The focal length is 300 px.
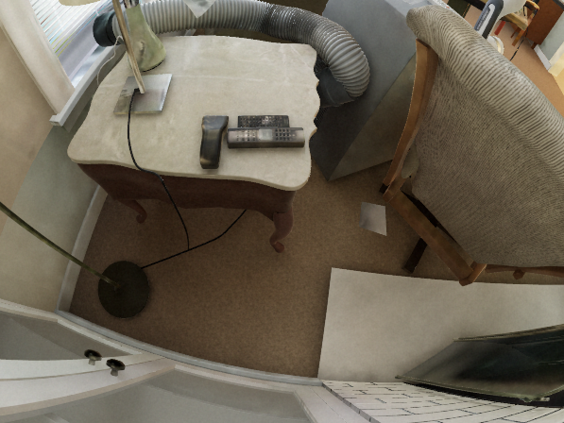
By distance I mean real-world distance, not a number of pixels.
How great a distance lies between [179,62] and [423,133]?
742mm

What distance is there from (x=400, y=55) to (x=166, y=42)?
0.77m

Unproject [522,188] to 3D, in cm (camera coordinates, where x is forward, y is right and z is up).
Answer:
(44.3, 46.4, 3.5)

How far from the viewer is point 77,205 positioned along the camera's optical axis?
103.7 cm

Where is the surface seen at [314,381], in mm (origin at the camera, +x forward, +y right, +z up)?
(927, 108, -599)

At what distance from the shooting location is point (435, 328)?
3.612ft

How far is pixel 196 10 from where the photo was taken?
0.62 meters

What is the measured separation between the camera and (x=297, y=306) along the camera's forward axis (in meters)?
1.12

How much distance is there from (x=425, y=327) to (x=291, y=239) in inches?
27.28

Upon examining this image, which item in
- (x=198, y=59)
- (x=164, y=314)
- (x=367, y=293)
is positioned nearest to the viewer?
(x=198, y=59)

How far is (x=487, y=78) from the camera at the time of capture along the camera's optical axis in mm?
285

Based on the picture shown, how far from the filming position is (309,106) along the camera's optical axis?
77.2 cm

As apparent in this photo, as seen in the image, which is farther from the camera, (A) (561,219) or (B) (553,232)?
(B) (553,232)

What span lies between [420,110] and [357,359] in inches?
37.01

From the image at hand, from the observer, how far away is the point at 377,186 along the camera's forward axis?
53.30 inches

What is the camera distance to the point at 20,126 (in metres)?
0.64

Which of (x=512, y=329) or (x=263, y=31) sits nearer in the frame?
(x=263, y=31)
